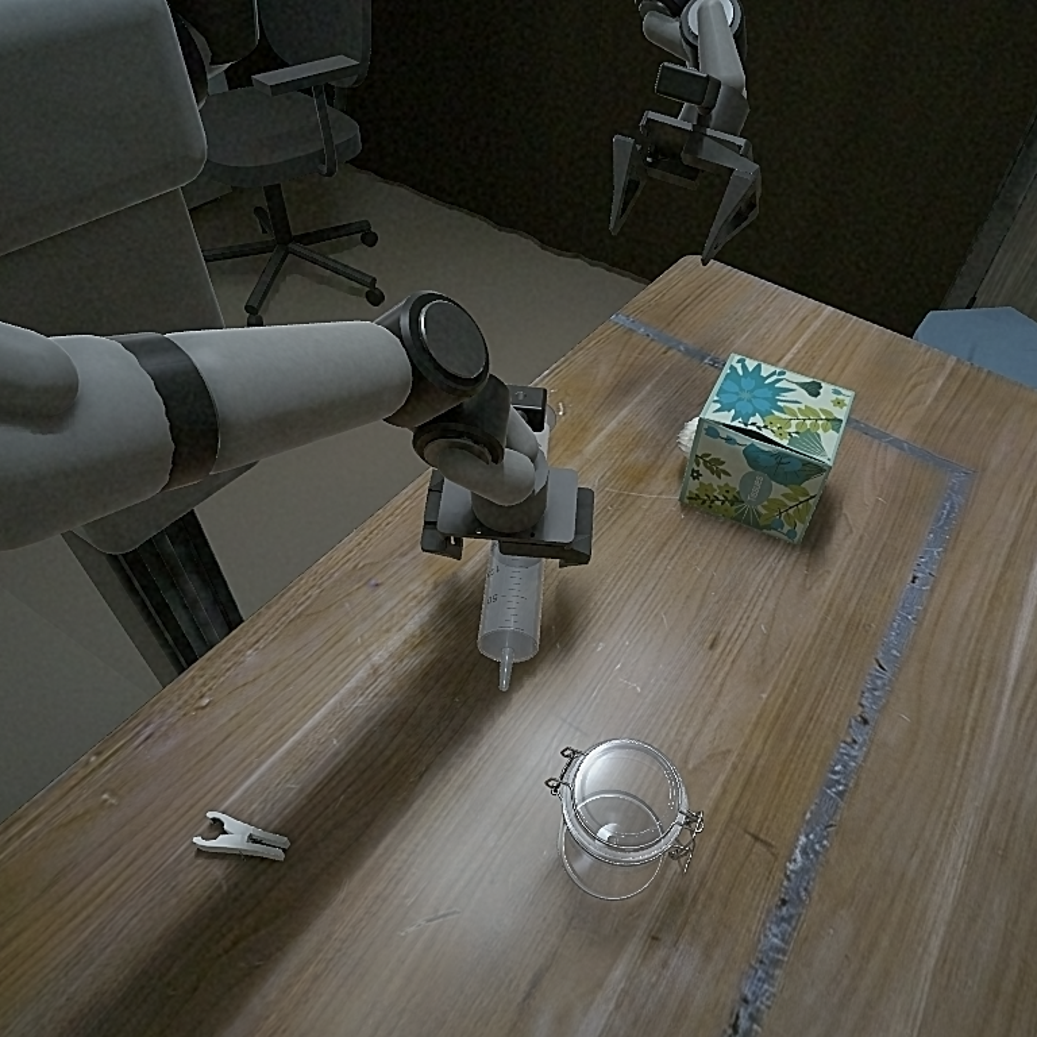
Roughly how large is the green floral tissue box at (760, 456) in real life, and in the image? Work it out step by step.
Actual span ≈ 15.5 cm
Opposite edges: (738, 523), (789, 371)
Apparent span = √((789 - 738)² + (523 - 371)²) = 160 px
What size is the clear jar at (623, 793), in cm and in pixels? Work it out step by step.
Actual span ≈ 10.7 cm
Opposite edges: (612, 738), (643, 891)
Apparent span = √((643 - 612)² + (891 - 738)²) = 156 px
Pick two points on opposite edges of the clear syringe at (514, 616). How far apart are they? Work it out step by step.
Actual span ≈ 4.6 cm
Opposite edges: (482, 613), (539, 620)
Apparent span = √((539 - 482)² + (620 - 613)²) = 57 px
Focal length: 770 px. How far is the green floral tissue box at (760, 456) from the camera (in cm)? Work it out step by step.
Depth = focal length · actual span / apparent span = 770 · 15.5 / 160 = 74.6 cm
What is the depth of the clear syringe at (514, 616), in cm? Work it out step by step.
Depth = focal length · actual span / apparent span = 770 · 4.6 / 57 = 62.1 cm
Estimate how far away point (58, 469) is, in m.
0.256
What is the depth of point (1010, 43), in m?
1.741
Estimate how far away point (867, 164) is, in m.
2.052
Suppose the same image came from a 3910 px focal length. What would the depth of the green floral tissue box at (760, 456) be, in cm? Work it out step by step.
Depth = focal length · actual span / apparent span = 3910 · 15.5 / 160 = 378.8 cm
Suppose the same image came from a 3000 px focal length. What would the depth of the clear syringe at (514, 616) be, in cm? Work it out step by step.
Depth = focal length · actual span / apparent span = 3000 · 4.6 / 57 = 242.1 cm
